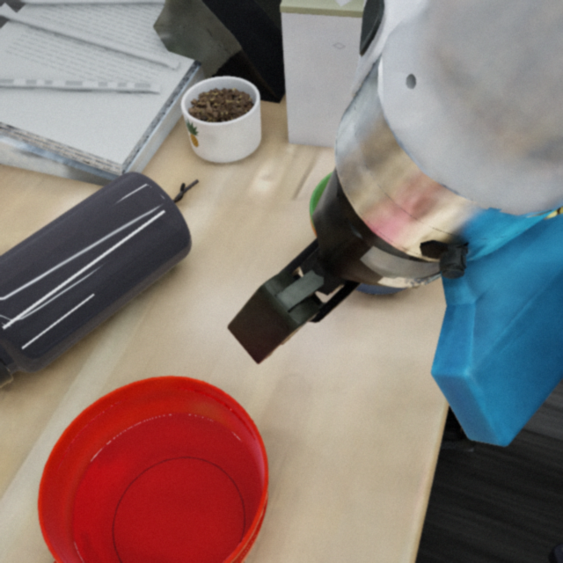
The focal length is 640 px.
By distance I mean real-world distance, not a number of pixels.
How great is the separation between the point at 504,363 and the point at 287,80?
0.460 m

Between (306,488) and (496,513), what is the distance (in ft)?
3.651

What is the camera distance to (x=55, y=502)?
15.66 inches

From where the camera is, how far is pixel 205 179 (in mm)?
668

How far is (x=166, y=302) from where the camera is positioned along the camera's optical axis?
569 millimetres

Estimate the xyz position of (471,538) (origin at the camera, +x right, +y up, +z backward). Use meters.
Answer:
(0.406, -0.550, -1.376)

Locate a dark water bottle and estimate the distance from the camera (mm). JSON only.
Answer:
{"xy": [87, 270], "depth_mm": 494}

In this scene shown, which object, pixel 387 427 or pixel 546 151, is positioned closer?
pixel 546 151

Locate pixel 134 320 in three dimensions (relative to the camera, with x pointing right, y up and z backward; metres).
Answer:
(-0.128, -0.034, -0.558)

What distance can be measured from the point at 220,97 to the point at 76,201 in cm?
18.4

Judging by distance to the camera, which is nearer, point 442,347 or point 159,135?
point 442,347

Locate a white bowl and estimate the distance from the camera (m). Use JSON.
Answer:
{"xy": [230, 138], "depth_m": 0.652}

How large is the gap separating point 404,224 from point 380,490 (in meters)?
0.274

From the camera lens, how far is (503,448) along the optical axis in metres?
1.503

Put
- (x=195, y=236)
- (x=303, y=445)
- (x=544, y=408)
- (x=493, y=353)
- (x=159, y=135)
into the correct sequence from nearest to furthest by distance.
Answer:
1. (x=493, y=353)
2. (x=303, y=445)
3. (x=195, y=236)
4. (x=159, y=135)
5. (x=544, y=408)

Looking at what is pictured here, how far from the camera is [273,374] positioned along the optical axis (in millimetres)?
517

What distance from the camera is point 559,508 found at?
140.6cm

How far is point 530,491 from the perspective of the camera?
1.435 meters

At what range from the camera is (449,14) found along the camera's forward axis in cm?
17.6
